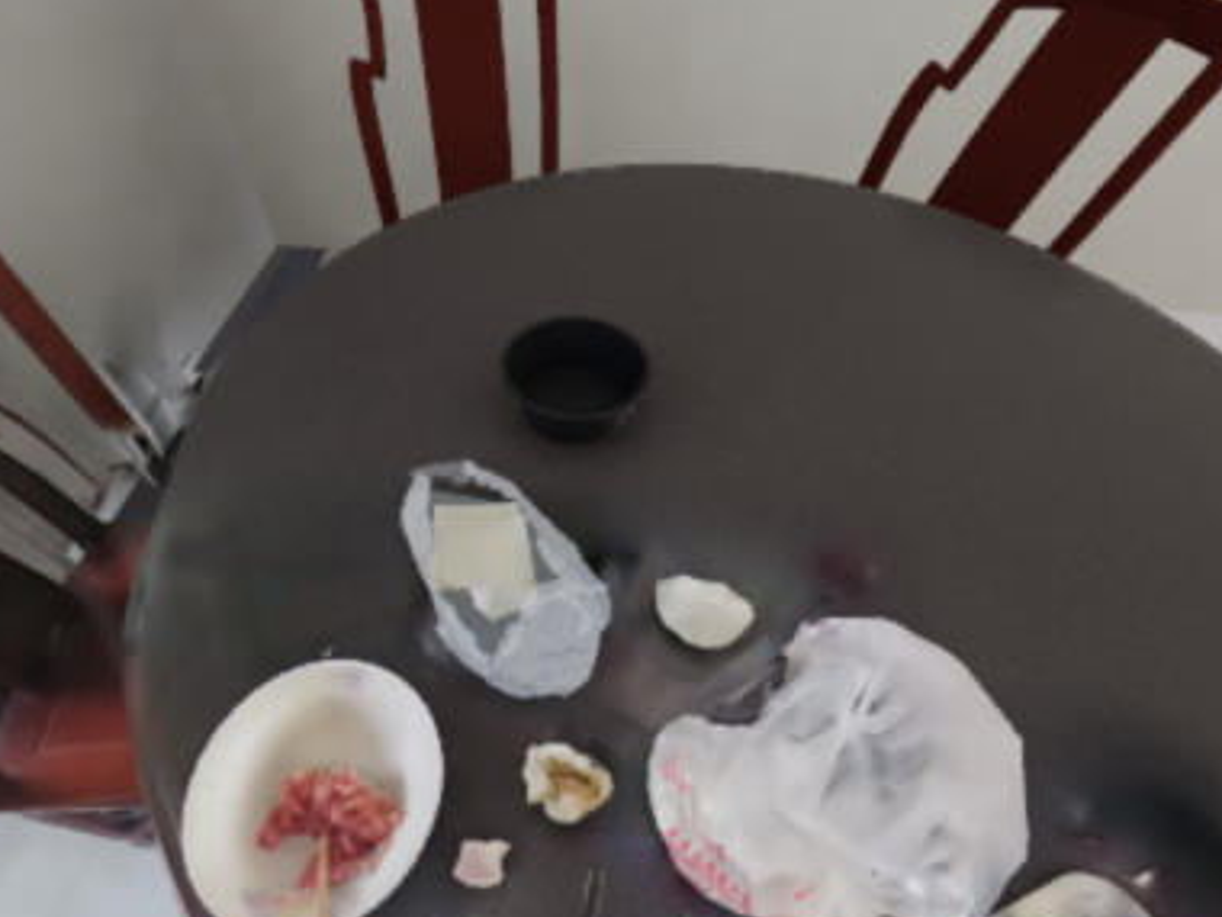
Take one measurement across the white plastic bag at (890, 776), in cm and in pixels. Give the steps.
Actual size ≈ 25.4 cm
Edge pixels: (650, 759), (1022, 786)
Apparent size = √((1022 - 650)² + (786 - 759)²) = 373 px
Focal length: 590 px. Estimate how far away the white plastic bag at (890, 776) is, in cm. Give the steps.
Distance from the camera = focal length · actual size / apparent size = 590 · 25.4 / 373 = 40.2 cm
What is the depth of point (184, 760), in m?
0.479
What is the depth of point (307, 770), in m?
0.453
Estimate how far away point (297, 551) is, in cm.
59.6
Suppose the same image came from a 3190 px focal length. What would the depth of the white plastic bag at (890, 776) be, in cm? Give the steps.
Distance from the camera = focal length · actual size / apparent size = 3190 · 25.4 / 373 = 217.2 cm
